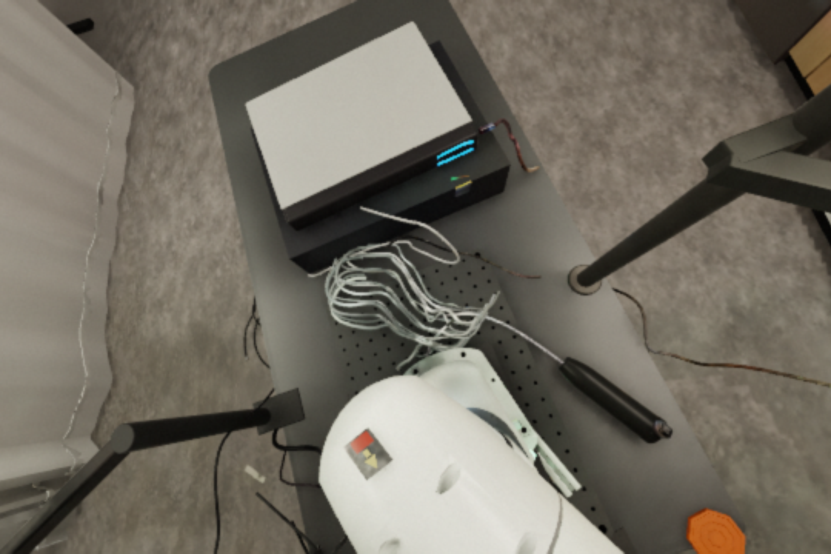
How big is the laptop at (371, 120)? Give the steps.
Physical size ≈ 33.9 cm
Edges: (268, 171), (449, 82)
Apparent size = sqrt((449 - 268)^2 + (171 - 82)^2) = 202 px
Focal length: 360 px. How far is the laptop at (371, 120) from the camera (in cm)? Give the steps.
Depth = focal length * physical size / apparent size = 360 * 33.9 / 202 = 60.4 cm
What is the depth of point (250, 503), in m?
1.43
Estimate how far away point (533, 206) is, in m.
0.66
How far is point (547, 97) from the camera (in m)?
1.68
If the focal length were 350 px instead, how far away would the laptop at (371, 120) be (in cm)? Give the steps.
Depth = focal length * physical size / apparent size = 350 * 33.9 / 202 = 58.7 cm
